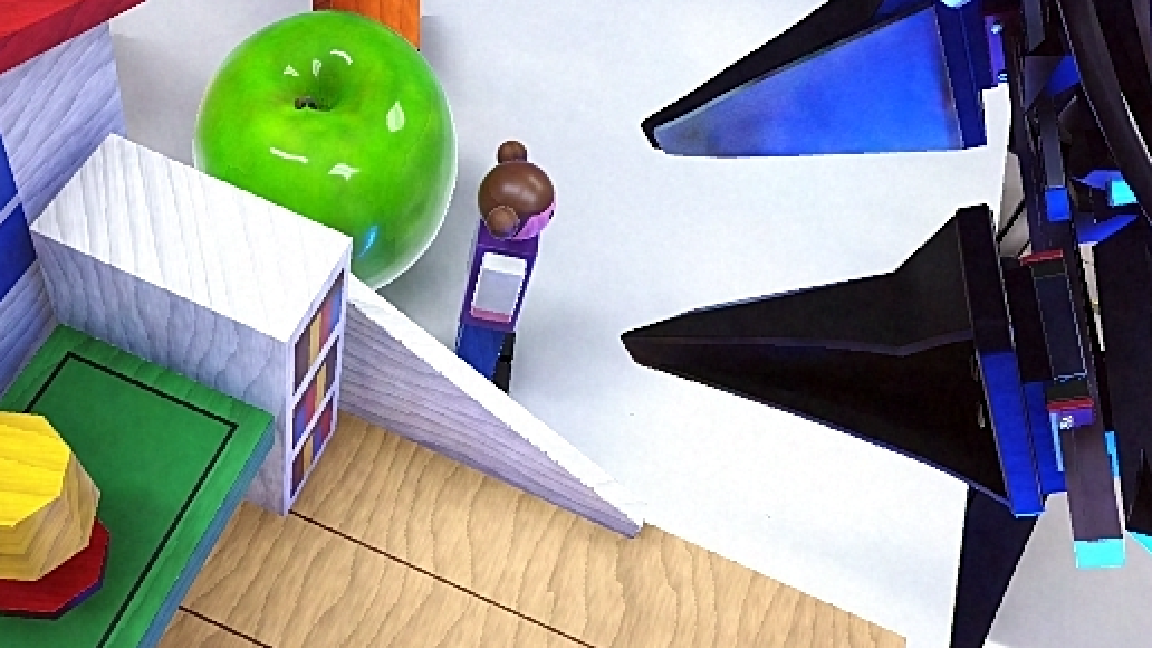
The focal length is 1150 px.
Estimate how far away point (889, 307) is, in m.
0.201
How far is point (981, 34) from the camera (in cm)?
24.6
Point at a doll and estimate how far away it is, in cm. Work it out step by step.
Pixel: (485, 298)
Opposite edges: (469, 256), (532, 272)
Apparent size = √((532 - 469)² + (272 - 256)²) = 65 px
Physical size ≈ 1.7 cm
Depth = focal length · physical size / apparent size = 1150 · 1.7 / 65 = 30.1 cm
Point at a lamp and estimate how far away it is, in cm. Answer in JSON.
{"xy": [39, 528], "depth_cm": 16.9}
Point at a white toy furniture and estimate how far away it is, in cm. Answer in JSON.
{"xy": [137, 255], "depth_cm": 20.2}
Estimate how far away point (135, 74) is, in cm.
39.1
